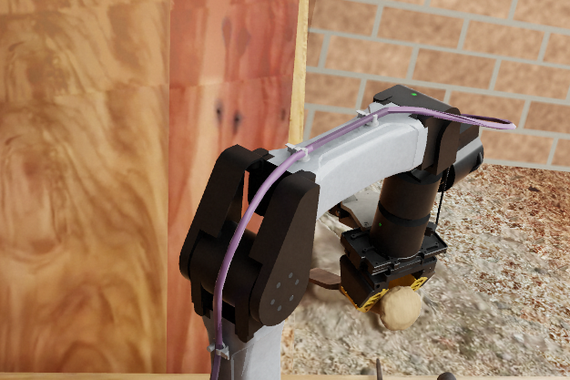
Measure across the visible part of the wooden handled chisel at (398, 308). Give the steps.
Physical span ~ 4.8 cm
Opposite edges: (384, 324), (414, 291)
Span in the image = sqrt((414 - 384)**2 + (324 - 291)**2) = 45 px
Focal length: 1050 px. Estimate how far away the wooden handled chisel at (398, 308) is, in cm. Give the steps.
Depth = focal length * physical span / span in the image = 1050 * 4.8 / 45 = 112.0 cm
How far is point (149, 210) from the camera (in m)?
1.457
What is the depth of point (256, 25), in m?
1.619
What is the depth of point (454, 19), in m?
2.735
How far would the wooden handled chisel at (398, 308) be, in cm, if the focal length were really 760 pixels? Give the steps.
Depth = focal length * physical span / span in the image = 760 * 4.8 / 45 = 81.1 cm
